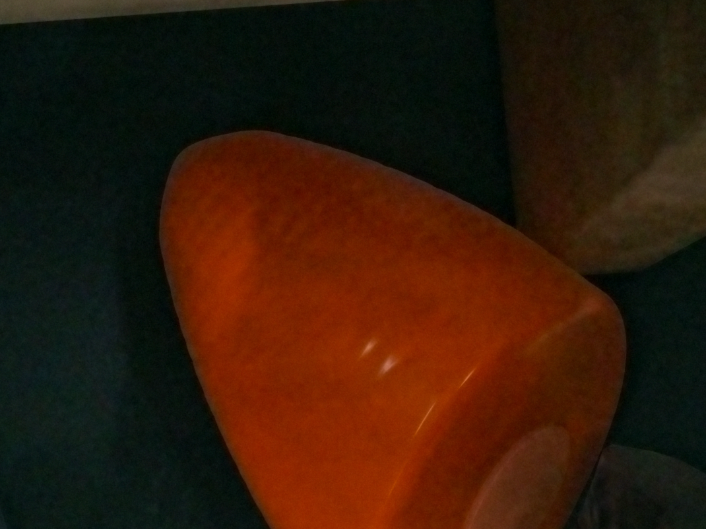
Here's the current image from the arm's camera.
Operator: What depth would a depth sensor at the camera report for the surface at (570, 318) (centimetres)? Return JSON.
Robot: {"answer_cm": 6.6}
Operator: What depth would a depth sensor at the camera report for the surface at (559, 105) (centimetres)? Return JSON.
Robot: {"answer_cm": 7.0}
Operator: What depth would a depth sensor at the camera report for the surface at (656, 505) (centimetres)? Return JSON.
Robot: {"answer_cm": 6.8}
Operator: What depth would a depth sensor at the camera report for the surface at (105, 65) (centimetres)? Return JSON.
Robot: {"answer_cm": 9.9}
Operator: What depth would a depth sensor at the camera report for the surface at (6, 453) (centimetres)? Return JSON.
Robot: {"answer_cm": 9.2}
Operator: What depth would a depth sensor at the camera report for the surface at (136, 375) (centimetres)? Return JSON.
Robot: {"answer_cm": 9.3}
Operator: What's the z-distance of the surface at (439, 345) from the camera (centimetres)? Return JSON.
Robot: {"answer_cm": 6.2}
